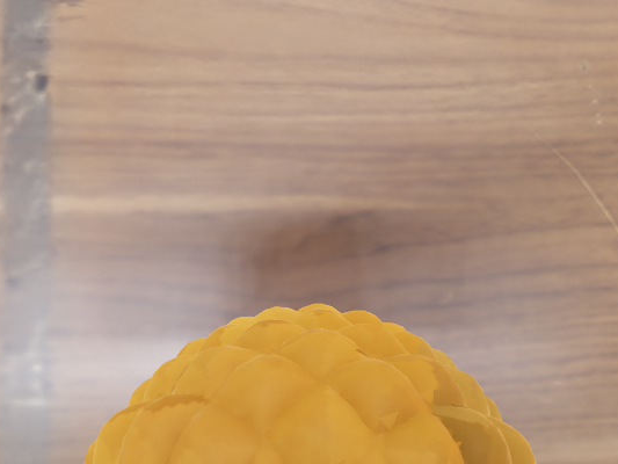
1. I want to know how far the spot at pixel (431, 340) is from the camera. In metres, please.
The depth of the spot at pixel (431, 340) is 0.230 m.
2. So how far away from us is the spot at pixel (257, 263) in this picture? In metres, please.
The spot at pixel (257, 263) is at a depth of 0.229 m.
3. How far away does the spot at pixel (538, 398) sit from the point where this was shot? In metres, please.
The spot at pixel (538, 398) lies at roughly 0.231 m from the camera.
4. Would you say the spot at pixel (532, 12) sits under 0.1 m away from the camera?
no
